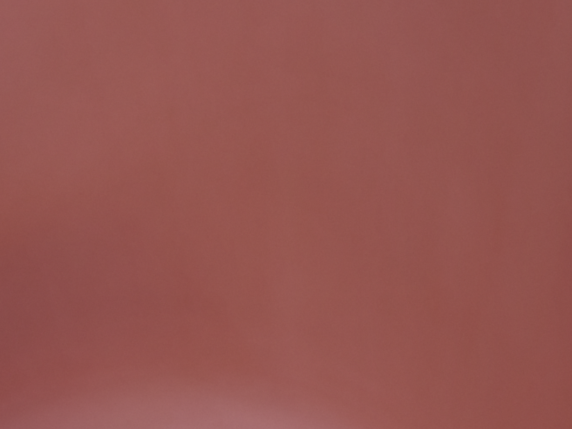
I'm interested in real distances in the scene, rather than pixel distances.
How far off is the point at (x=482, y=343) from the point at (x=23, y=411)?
approx 11cm
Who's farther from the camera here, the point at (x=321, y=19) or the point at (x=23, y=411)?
The point at (x=23, y=411) is farther.
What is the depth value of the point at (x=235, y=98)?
About 26cm from the camera.
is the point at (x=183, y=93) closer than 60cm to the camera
yes
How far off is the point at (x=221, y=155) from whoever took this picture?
The camera is 28cm from the point at (x=221, y=155).
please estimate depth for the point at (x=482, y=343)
The camera is 27cm from the point at (x=482, y=343).
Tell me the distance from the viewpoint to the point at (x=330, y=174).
The depth is 27cm.
